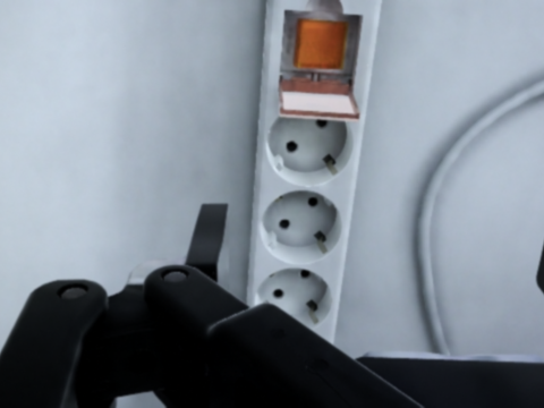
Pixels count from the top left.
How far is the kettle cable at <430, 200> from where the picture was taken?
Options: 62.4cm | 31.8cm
31.8cm
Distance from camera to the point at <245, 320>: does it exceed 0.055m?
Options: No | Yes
Yes
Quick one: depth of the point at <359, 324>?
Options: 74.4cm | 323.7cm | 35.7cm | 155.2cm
35.7cm
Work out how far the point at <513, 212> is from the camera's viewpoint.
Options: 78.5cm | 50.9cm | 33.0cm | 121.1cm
33.0cm
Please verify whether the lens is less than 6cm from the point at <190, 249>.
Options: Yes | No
No
